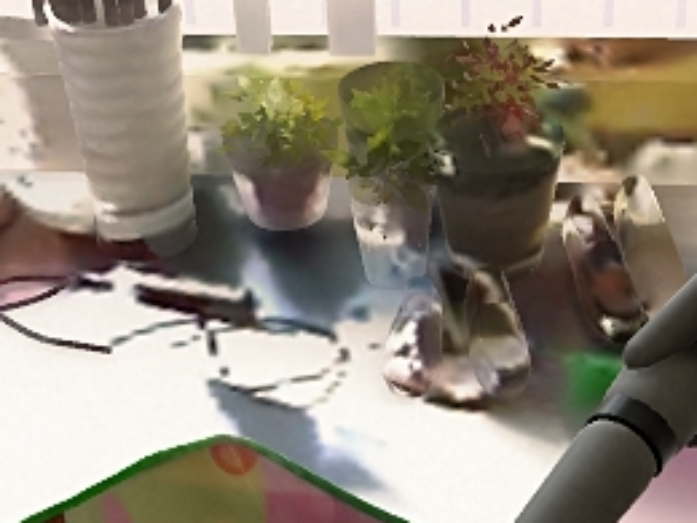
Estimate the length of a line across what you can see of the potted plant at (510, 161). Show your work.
Real size ≈ 21.0 cm
Opposite edges: (429, 146), (560, 171)
Apparent size = √((560 - 429)² + (171 - 146)²) = 133 px
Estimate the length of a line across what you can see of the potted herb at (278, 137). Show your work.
Real size ≈ 25.4 cm
Opposite edges: (268, 230), (285, 80)
Apparent size = √((285 - 268)² + (230 - 80)²) = 151 px
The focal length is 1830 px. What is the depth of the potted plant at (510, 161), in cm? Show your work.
Depth = focal length · real size / apparent size = 1830 · 21.0 / 133 = 288.9 cm
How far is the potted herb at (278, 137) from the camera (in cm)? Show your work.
Depth = focal length · real size / apparent size = 1830 · 25.4 / 151 = 307.8 cm
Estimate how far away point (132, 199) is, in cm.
303.7
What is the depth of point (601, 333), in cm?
286.7
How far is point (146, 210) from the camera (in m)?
3.052
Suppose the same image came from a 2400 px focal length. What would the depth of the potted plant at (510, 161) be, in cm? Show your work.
Depth = focal length · real size / apparent size = 2400 · 21.0 / 133 = 378.9 cm
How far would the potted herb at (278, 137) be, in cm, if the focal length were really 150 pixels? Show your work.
Depth = focal length · real size / apparent size = 150 · 25.4 / 151 = 25.2 cm
